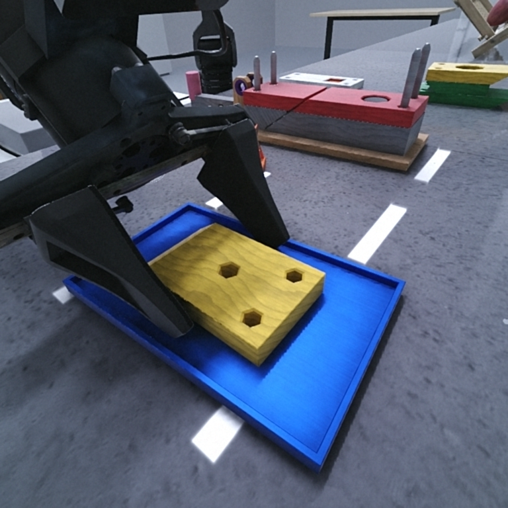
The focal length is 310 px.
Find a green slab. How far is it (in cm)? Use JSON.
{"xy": [436, 85], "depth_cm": 42.9}
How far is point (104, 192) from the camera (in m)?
0.147
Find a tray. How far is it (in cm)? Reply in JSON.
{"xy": [351, 316], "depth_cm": 15.4}
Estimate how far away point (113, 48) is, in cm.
13.9
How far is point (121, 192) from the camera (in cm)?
15.8
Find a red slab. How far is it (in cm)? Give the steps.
Location: (331, 104)
Endpoints: (305, 101), (423, 112)
Apparent span = sqrt((423 - 305)**2 + (112 - 101)**2) = 119 px
True span ~ 10.9 cm
Distance = focal length * true span / apparent span = 310 * 10.9 / 119 = 28.4 cm
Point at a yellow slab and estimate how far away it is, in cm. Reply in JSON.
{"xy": [444, 73], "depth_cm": 41.8}
